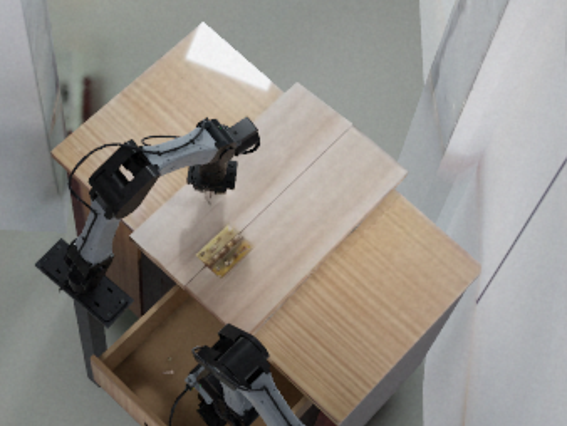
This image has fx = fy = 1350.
the brass hinge at (228,257) camera range = 2.9 meters
the wooden board at (282,264) camera distance = 2.9 meters
viewer distance to the surface at (136,416) = 3.0 meters
depth at the surface at (109,297) = 2.9 meters
the surface at (193,292) depth value = 2.9 meters
the surface at (173,410) camera depth = 2.9 meters
